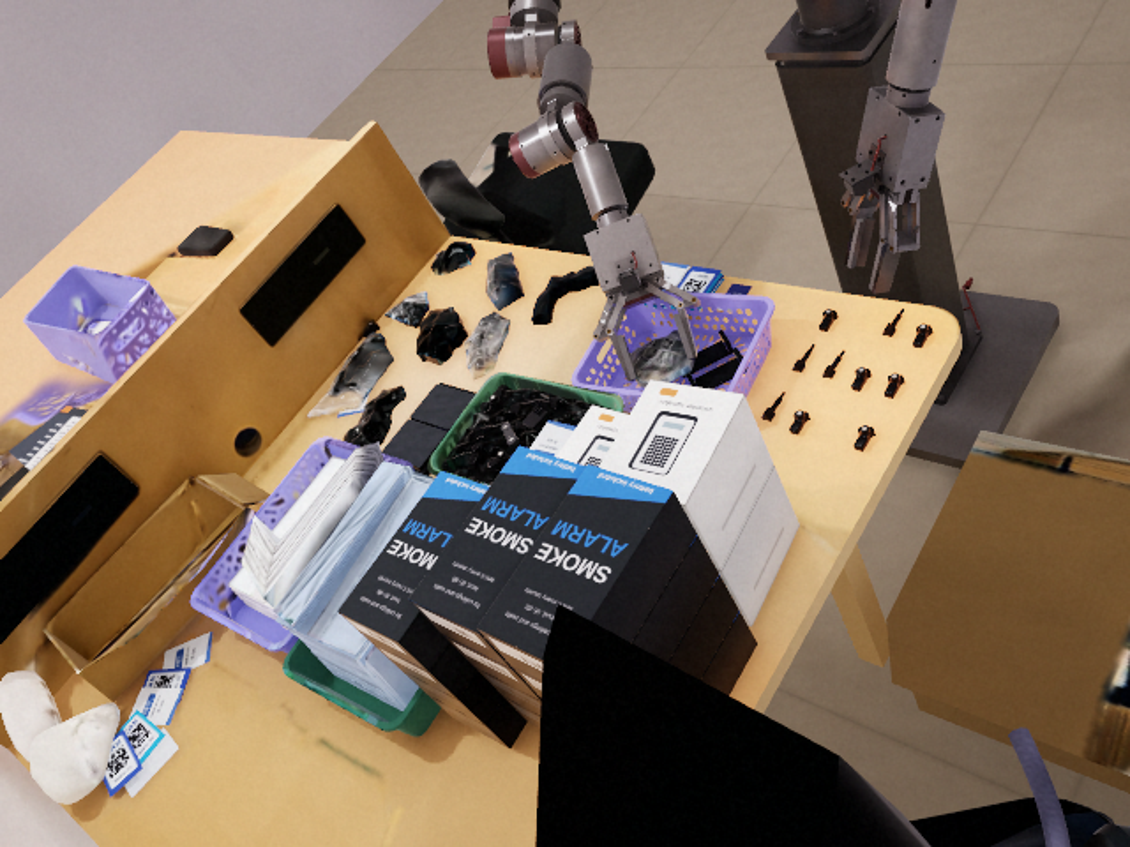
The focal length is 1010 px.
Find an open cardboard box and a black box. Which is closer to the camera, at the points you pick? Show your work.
Open cardboard box: at (99, 627), depth ≈ 146.4 cm
Black box: at (629, 549), depth ≈ 85.0 cm
Comparison: 85.0 < 146.4
Closer: black box
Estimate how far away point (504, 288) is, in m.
1.615
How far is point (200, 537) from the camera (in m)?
1.533
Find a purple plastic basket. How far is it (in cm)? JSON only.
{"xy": [758, 306], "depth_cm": 130.6}
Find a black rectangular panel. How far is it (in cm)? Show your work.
Position in the image: (271, 297)
Opposite edges: (256, 326), (351, 223)
Size in pixels = √((351 - 256)² + (326 - 223)²) = 140 px
Actual size ≈ 23.6 cm
Depth = focal length × actual size / size in pixels = 1010 × 23.6 / 140 = 170.3 cm
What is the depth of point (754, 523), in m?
1.039
